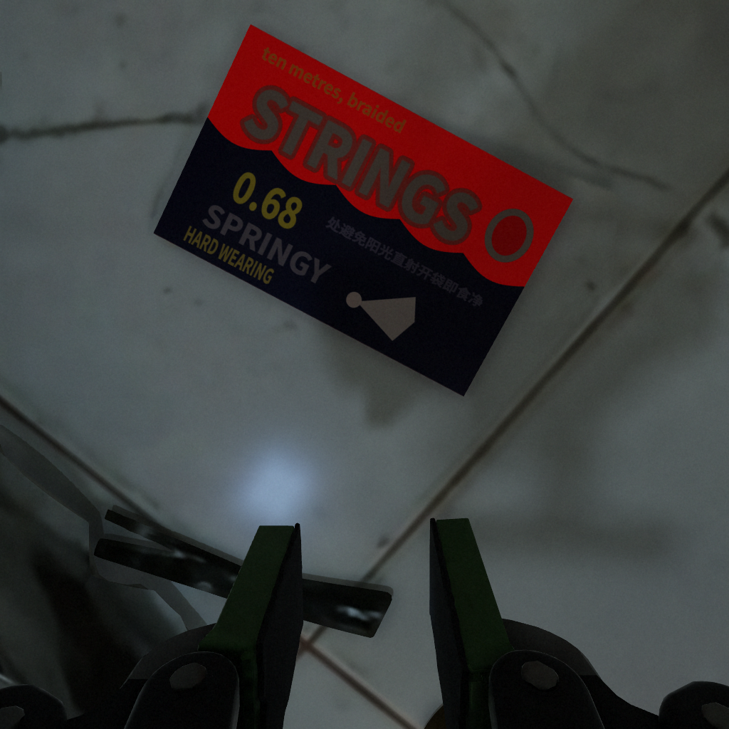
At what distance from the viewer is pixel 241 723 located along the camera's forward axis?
0.203 feet

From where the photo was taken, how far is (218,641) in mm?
62

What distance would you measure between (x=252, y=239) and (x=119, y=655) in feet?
0.517

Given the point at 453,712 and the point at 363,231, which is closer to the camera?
the point at 453,712

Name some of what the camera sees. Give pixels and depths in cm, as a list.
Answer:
- black strip (181, 567): 17.5 cm

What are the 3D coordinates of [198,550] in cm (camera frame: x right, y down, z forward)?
(-6.5, 7.3, 17.4)

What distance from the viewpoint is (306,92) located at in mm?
157

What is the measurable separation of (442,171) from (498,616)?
0.141 metres

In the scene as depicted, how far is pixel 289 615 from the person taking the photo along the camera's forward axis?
82mm

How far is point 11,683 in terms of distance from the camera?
15.5 cm

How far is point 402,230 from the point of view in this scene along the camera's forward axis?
0.161m

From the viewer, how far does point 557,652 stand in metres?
0.066

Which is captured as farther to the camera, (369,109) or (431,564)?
(369,109)

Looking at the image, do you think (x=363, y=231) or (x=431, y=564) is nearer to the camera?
(x=431, y=564)

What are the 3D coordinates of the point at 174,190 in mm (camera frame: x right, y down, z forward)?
(-69, -63, 162)

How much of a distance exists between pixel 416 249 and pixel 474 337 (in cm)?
3.9

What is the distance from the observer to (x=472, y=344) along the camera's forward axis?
164mm

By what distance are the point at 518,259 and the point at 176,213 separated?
12.6cm
